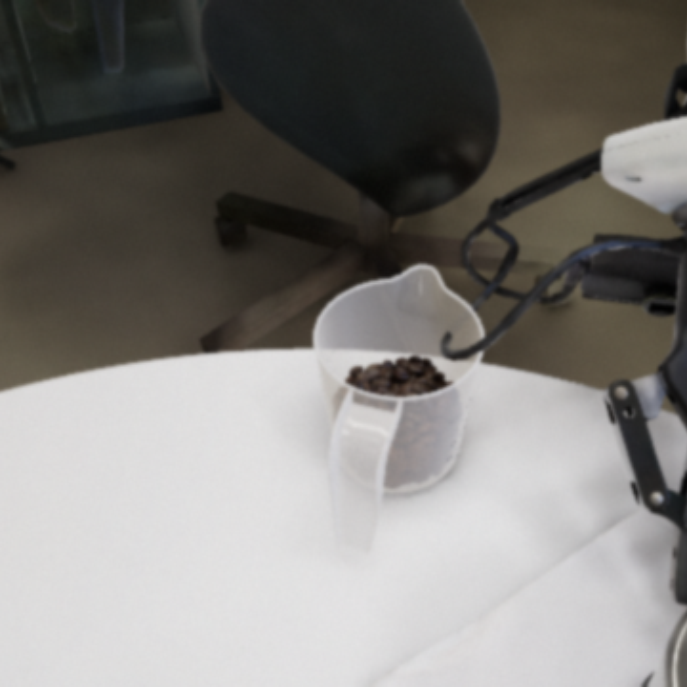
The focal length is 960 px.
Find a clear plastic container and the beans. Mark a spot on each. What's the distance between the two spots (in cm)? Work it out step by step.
Clear plastic container: at (413, 323), depth ~ 50.9 cm
Beans: at (422, 382), depth ~ 50.6 cm
Difference in the image plane ~ 3.2 cm
Depth difference = 50.9 - 50.6 = 0.3 cm
Total distance = sqrt(difference in the image plane**2 + depth difference**2) = sqrt(3.2**2 + 0.3**2) = 3.2 cm
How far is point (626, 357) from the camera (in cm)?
160.9
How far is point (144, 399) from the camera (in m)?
0.54
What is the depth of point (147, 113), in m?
2.04
